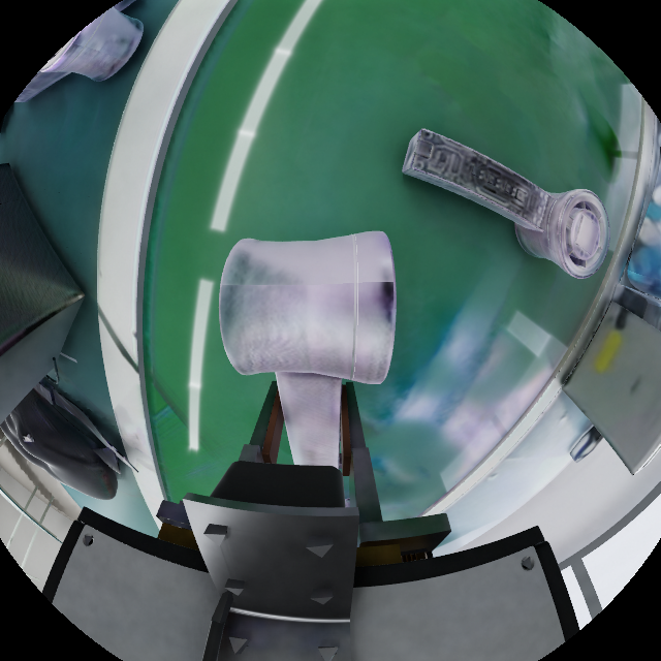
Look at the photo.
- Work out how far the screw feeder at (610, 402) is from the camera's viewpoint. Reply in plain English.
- From where the picture was taken, the screw feeder at (610, 402) is about 6.3 in away.
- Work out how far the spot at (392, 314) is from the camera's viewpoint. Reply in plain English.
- From where the picture was taken, the spot at (392, 314) is about 2.9 in away.
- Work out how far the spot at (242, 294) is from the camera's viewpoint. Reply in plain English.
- From where the picture was taken, the spot at (242, 294) is about 3.1 in away.
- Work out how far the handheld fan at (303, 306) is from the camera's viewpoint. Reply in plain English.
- From where the picture was taken, the handheld fan at (303, 306) is about 3.1 in away.
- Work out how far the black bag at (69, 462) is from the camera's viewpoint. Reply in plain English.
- From where the picture was taken, the black bag at (69, 462) is about 7.4 in away.
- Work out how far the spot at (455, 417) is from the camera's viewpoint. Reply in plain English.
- From where the picture was taken, the spot at (455, 417) is about 9.7 in away.
